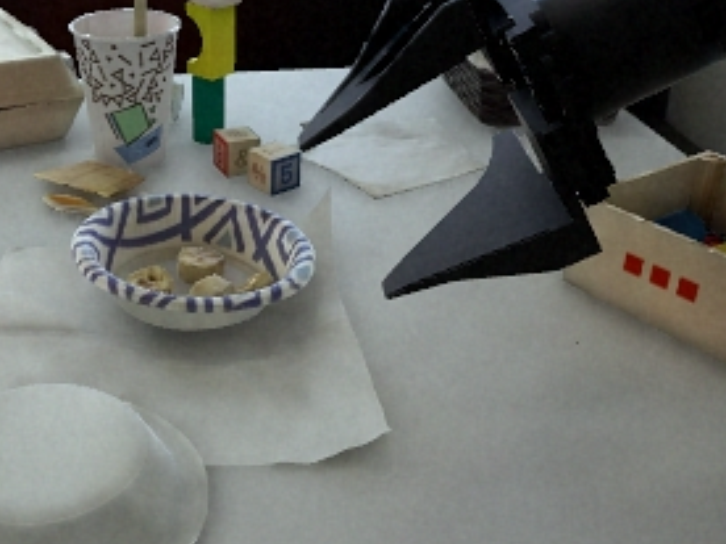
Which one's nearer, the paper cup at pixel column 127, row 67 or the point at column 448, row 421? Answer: The point at column 448, row 421
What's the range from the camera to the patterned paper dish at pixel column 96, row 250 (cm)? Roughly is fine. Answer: About 61cm
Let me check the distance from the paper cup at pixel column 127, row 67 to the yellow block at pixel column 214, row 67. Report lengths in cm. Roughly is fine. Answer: About 9cm
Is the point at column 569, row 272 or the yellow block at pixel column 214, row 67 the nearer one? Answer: The point at column 569, row 272
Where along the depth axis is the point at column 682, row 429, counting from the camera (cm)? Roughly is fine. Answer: About 56cm
